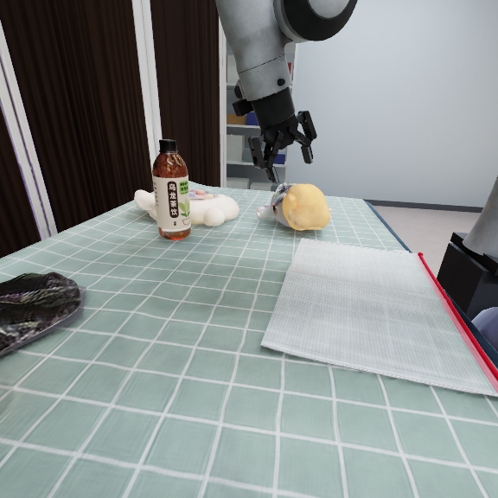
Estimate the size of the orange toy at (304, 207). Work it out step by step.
True span ~ 13.6 cm
Edges: (271, 198), (330, 214)
Span in the image = sqrt((330 - 271)**2 + (214 - 198)**2) = 61 px
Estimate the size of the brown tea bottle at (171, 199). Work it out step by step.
True span ~ 16.4 cm
Edges: (168, 153), (174, 240)
Span in the image = sqrt((174 - 168)**2 + (240 - 153)**2) = 87 px
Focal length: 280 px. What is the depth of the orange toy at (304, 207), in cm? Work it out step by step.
Distance from the camera = focal length * true span / span in the image = 280 * 13.6 / 61 = 62.4 cm
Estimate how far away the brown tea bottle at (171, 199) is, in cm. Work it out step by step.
Distance from the camera = focal length * true span / span in the image = 280 * 16.4 / 87 = 52.8 cm
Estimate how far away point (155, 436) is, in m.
0.21
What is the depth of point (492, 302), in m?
0.54
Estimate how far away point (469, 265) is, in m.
0.56
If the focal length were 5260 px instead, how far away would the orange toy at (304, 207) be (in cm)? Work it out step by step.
Distance from the camera = focal length * true span / span in the image = 5260 * 13.6 / 61 = 1172.7 cm
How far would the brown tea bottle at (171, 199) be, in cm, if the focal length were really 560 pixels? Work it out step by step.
Distance from the camera = focal length * true span / span in the image = 560 * 16.4 / 87 = 105.6 cm
